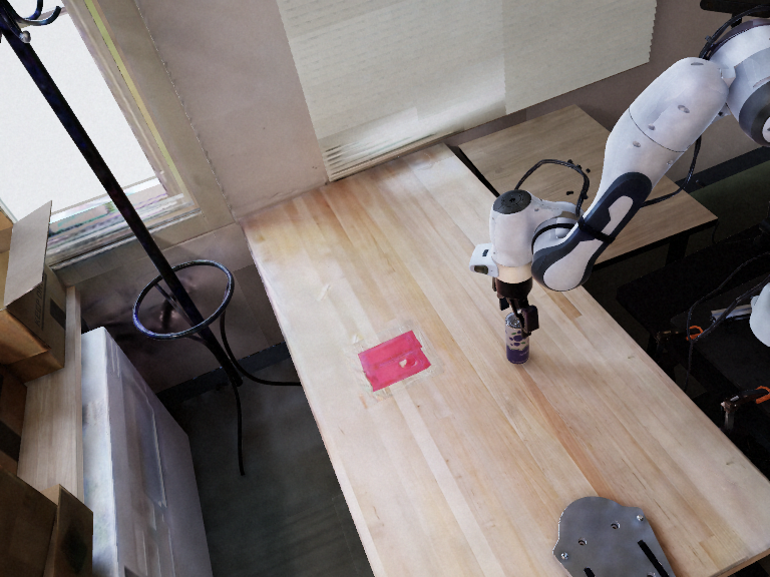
The width of the flat red rectangle at <384, 365> is about 0.7 feet.
